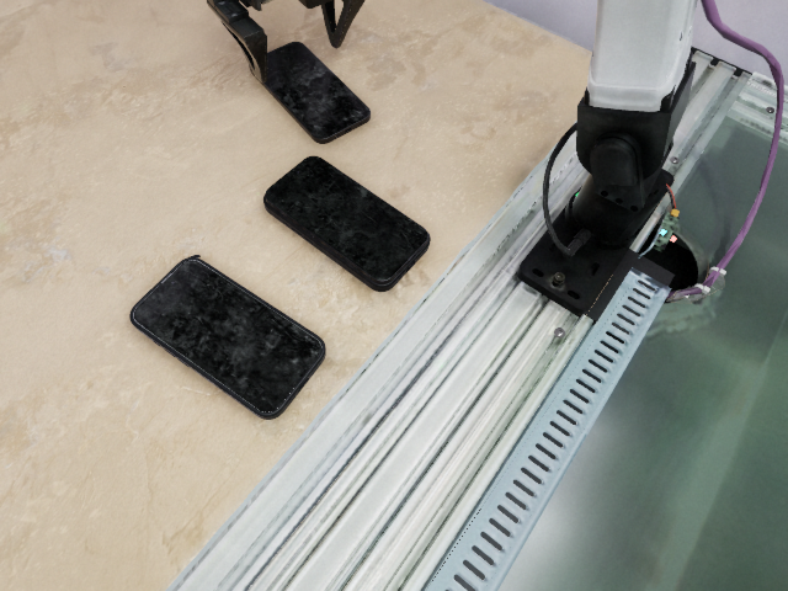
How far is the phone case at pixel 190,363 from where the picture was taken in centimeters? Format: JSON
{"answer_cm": 39}
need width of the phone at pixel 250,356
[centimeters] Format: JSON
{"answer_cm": 7}
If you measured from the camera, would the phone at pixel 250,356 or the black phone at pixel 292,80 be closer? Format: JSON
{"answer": "phone"}
